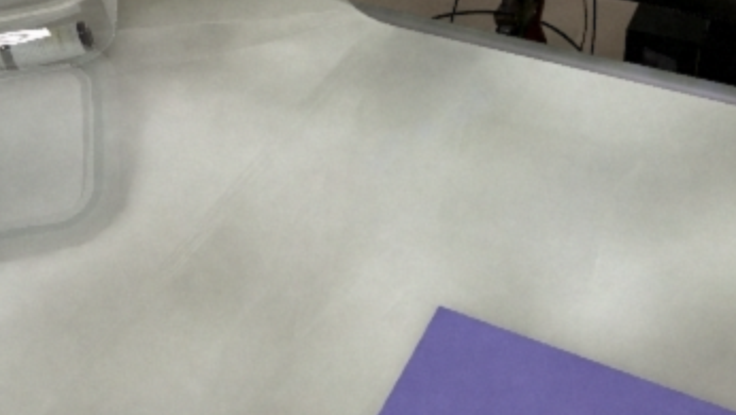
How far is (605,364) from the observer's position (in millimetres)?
469

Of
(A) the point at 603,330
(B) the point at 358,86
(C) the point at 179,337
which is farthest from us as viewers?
(B) the point at 358,86

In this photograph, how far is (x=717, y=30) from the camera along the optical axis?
3.417ft

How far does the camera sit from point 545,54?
63.9cm

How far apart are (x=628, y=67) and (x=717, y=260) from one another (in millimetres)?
181

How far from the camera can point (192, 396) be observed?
0.49m

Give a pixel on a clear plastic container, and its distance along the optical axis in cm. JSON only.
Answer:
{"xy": [35, 101], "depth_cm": 62.0}

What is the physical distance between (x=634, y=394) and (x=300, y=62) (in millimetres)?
349

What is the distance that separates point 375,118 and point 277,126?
0.07 meters

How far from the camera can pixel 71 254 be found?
573mm

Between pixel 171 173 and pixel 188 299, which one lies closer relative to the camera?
pixel 188 299

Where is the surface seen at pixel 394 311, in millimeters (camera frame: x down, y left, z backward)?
(59, -15, -510)

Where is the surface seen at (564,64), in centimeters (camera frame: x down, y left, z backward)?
(-10.2, -14.1, -62.7)

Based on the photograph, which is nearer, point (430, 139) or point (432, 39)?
point (430, 139)

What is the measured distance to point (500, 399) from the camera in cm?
46.4

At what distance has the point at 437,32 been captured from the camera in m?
0.67

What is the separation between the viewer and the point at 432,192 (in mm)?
565

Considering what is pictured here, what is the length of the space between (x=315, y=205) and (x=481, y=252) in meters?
0.11
